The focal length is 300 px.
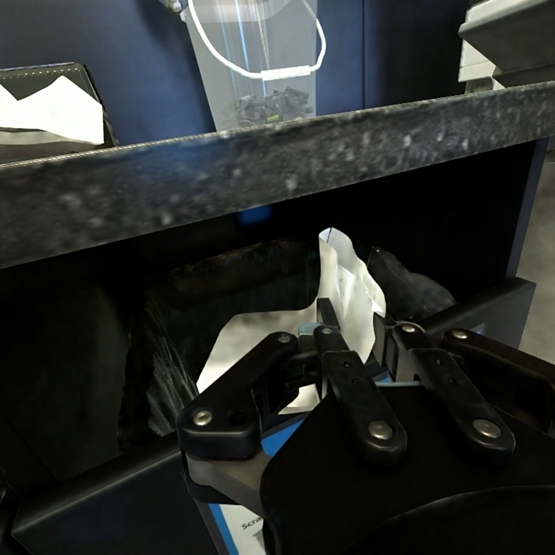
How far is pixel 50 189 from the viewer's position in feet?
0.351

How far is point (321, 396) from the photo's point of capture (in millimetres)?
122

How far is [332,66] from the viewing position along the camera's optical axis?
0.747 m

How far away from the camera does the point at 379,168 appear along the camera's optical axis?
0.161m

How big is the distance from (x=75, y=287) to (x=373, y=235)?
42.2 centimetres

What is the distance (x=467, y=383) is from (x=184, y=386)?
1.501ft

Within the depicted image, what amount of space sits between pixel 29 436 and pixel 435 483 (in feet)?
0.716

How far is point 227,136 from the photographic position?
0.124 m

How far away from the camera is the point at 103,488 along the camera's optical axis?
18.1cm

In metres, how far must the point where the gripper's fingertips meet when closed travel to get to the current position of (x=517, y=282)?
0.250

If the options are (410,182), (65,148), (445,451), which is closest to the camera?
(445,451)

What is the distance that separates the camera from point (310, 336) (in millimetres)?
134

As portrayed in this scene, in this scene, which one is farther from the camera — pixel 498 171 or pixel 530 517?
pixel 498 171

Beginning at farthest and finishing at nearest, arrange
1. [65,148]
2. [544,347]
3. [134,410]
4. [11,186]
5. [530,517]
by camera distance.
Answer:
[544,347] → [134,410] → [65,148] → [11,186] → [530,517]

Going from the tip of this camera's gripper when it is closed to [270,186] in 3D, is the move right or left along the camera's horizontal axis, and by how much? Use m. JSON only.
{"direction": "left", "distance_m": 0.042}

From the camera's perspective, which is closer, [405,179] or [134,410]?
[134,410]

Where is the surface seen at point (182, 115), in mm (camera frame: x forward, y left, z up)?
(655, 207, 354)

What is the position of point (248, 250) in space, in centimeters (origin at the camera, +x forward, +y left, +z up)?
(60.7, 5.9, 5.5)

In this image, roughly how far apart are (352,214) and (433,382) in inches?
18.45

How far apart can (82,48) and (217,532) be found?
764mm

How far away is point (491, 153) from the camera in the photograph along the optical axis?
29.2 centimetres

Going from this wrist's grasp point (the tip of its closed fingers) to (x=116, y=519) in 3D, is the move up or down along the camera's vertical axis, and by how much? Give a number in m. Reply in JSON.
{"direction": "down", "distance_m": 0.134}

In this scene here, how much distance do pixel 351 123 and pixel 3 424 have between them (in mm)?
241

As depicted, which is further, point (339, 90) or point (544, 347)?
point (339, 90)

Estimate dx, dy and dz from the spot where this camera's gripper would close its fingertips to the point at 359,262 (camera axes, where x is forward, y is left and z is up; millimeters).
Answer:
(8, -11, 30)

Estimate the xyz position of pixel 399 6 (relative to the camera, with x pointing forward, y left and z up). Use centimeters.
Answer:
(76.1, -30.9, 68.6)

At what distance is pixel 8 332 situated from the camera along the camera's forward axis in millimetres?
189
